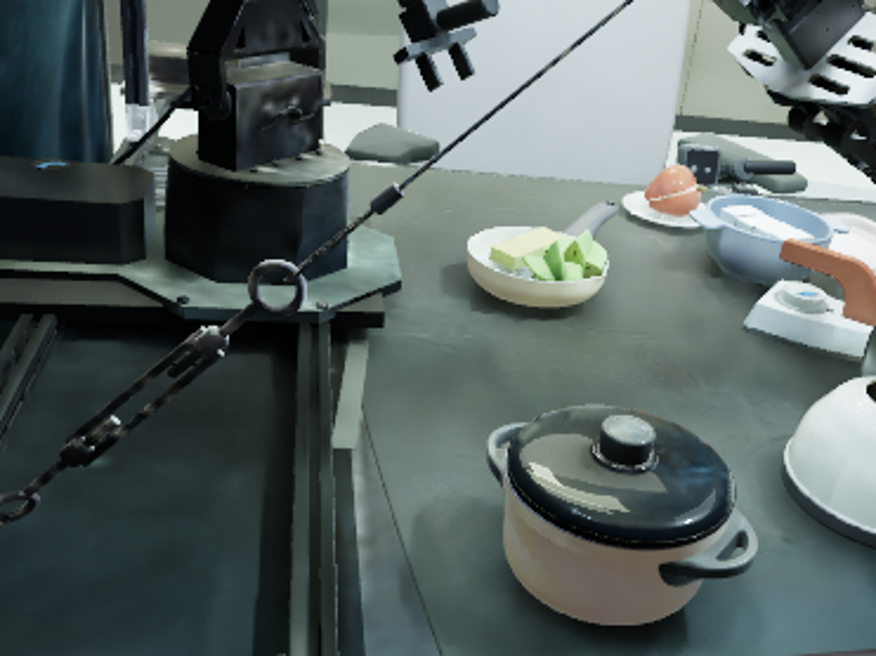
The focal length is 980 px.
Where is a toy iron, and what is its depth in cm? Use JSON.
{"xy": [780, 307], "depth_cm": 79.4}
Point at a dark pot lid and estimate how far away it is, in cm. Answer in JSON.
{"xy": [648, 463], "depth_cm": 47.5}
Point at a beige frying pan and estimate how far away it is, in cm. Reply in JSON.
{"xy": [504, 281], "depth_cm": 76.1}
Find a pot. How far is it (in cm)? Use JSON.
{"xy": [572, 591], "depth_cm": 45.8}
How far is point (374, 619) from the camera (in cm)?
45.7
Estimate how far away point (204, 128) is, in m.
0.658
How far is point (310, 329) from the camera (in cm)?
67.2
